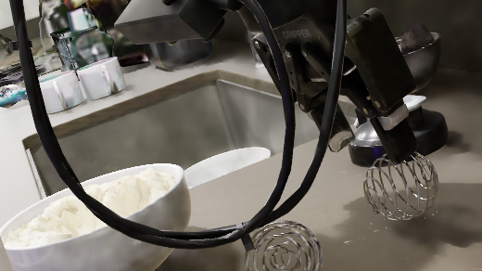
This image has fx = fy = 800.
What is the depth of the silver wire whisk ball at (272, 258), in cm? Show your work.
Real size ≈ 5.3 cm
Edge pixels: (244, 258), (322, 258)
Apparent size = 322 - 244 = 78 px
Distance = focal length × real size / apparent size = 800 × 5.3 / 78 = 54.4 cm
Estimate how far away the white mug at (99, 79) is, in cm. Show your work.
Real size ≈ 8.6 cm
Edge pixels: (82, 86), (122, 72)
Apparent size = √((122 - 82)² + (86 - 72)²) = 42 px
Distance = focal length × real size / apparent size = 800 × 8.6 / 42 = 163.8 cm
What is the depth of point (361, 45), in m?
0.48
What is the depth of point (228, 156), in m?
1.46
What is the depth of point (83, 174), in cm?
155.5
